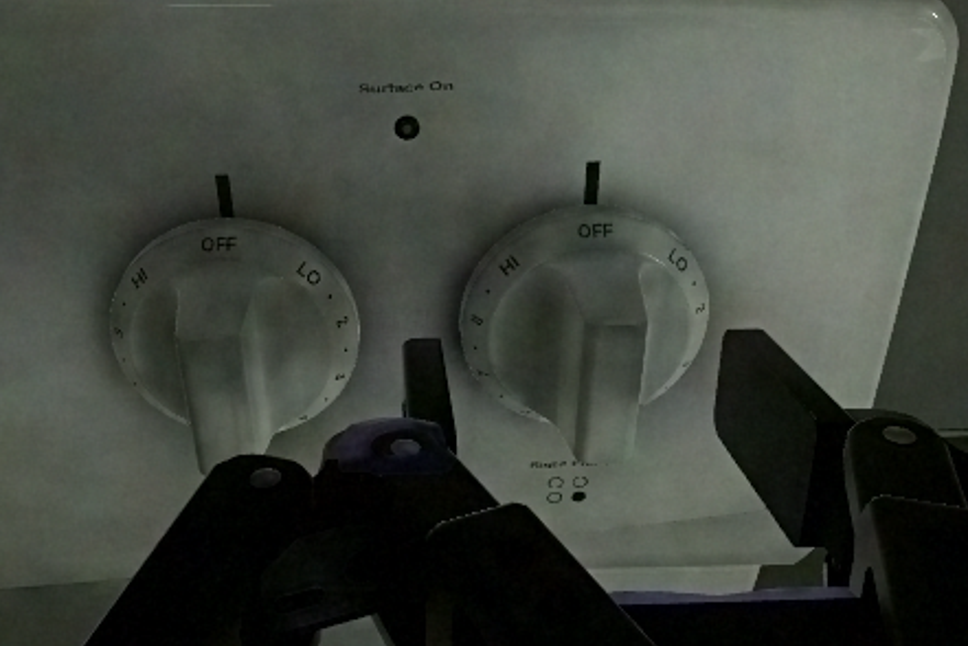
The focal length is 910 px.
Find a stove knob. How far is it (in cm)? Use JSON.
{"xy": [185, 315], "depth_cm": 16.8}
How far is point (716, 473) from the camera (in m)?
0.222
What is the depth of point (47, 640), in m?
0.294
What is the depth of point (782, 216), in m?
0.188
